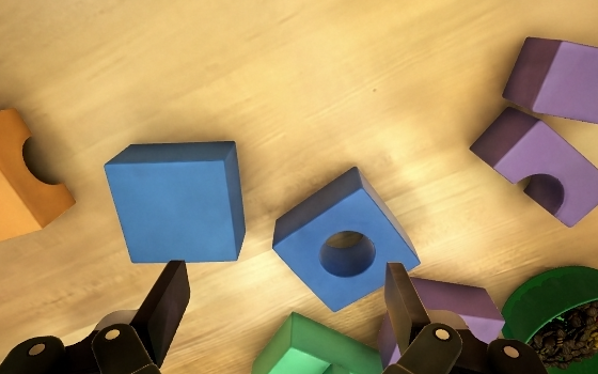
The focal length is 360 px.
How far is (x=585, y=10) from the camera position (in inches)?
8.48

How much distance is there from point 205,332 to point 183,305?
20.2 cm

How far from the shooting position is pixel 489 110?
0.794 ft

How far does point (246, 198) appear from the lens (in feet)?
0.899

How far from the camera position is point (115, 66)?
0.777 ft

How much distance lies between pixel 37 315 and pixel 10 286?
0.115 ft

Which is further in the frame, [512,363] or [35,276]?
[35,276]

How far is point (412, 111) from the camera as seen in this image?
0.800ft

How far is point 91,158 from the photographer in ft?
0.865

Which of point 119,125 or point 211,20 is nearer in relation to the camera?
point 211,20

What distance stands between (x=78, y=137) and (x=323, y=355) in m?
0.248

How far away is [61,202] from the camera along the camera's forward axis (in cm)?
26.4

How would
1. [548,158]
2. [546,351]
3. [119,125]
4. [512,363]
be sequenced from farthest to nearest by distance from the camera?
1. [546,351]
2. [119,125]
3. [548,158]
4. [512,363]

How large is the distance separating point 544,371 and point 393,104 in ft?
0.592

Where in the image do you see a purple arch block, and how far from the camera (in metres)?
(514, 145), 0.213 metres

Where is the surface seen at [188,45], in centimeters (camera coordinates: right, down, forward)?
(-6.9, -8.9, 23.0)

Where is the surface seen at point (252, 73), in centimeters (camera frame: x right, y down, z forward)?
(-3.0, -7.4, 23.6)

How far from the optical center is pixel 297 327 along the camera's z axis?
1.004 feet

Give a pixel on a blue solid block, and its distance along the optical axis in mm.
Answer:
[173, 183], 228 mm
